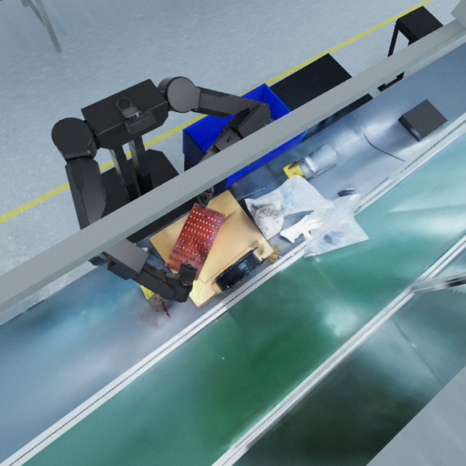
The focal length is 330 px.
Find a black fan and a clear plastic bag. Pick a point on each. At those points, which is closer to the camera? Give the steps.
Black fan: at (234, 273), depth ≈ 124.7 cm
Clear plastic bag: at (270, 206), depth ≈ 155.3 cm
Depths: 124.7 < 155.3
Closer to the camera: black fan
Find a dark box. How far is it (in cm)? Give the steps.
Location: (421, 119)
Edges: (412, 109), (433, 131)
Apparent size = √((433 − 412)² + (131 − 109)²) = 30 px
Real size ≈ 17.3 cm
Distance = focal length × real size / apparent size = 330 × 17.3 / 30 = 190.3 cm
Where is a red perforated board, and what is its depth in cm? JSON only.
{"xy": [196, 233], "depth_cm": 143.6}
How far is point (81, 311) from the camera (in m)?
1.31
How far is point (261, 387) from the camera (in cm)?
132.6
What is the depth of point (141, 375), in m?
1.28
